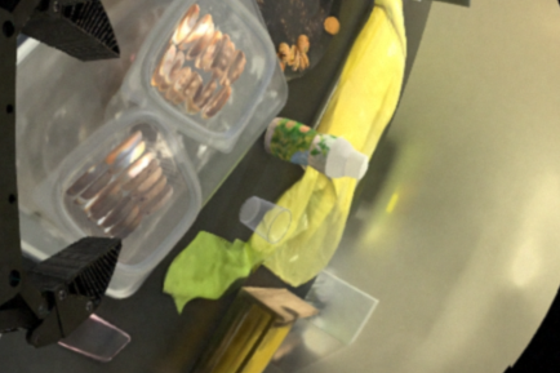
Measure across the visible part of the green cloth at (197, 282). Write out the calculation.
Physical size: about 19.7 cm
Opposite edges: (175, 306), (238, 239)
Size in the image = sqrt((238 - 175)^2 + (306 - 239)^2) = 92 px
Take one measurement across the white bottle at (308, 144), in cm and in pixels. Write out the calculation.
Physical size: about 6.7 cm
Opposite edges: (301, 165), (314, 130)
Size in the image = sqrt((314 - 301)^2 + (165 - 130)^2) = 37 px
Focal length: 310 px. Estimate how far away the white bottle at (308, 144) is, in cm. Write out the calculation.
Depth = focal length * physical size / size in the image = 310 * 6.7 / 37 = 56.1 cm
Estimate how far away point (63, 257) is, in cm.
13.6
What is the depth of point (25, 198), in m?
0.215
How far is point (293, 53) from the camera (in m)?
0.522
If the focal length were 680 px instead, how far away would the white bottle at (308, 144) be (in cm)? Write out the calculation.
Depth = focal length * physical size / size in the image = 680 * 6.7 / 37 = 123.1 cm
